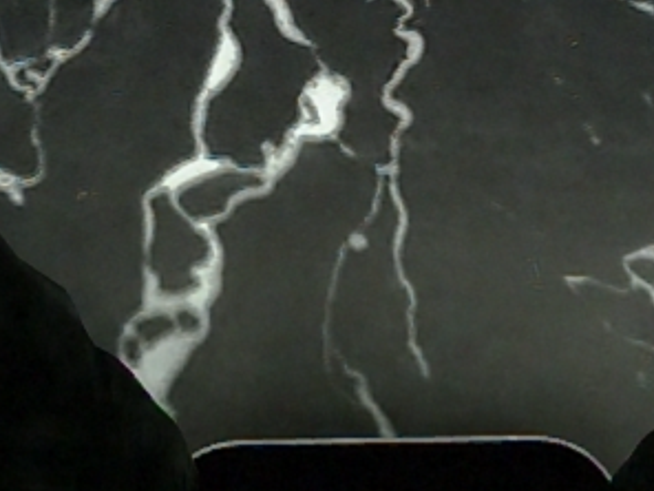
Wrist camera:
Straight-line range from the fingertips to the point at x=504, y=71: 12.5 cm.
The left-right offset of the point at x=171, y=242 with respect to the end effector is 4.5 cm left.
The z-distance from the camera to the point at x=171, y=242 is 17.1 cm.
